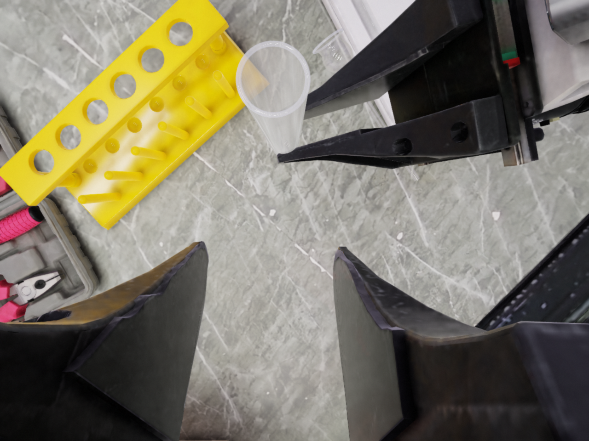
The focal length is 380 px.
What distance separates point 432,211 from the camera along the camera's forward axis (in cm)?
41.6

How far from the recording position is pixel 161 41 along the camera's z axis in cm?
31.0

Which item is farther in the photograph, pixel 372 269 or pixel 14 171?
pixel 372 269

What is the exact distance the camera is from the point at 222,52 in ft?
1.256

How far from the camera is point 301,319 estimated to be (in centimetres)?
42.8

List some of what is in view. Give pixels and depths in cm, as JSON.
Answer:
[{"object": "clear flared tube", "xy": [331, 49], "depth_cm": 36.9}, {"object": "clear test tube", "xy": [284, 96], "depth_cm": 15.0}, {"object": "yellow test tube rack", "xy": [162, 130], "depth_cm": 32.7}]

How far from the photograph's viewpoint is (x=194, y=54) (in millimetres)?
314

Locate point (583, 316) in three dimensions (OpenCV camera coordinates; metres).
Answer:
(0.331, 0.110, 0.434)

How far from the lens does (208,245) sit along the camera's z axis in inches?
16.53

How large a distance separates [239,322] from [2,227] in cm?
26.6

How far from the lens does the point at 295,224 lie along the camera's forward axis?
1.369 ft

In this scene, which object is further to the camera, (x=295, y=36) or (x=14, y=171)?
(x=295, y=36)

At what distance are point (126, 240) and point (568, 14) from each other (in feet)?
1.371

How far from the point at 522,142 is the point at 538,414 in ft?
0.493

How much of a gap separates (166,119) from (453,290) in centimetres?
36.0

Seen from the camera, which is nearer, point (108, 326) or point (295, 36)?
point (108, 326)

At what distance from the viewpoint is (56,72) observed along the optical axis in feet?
1.318

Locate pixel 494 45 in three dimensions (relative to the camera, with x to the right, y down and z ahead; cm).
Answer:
(7.5, -6.6, 14.3)
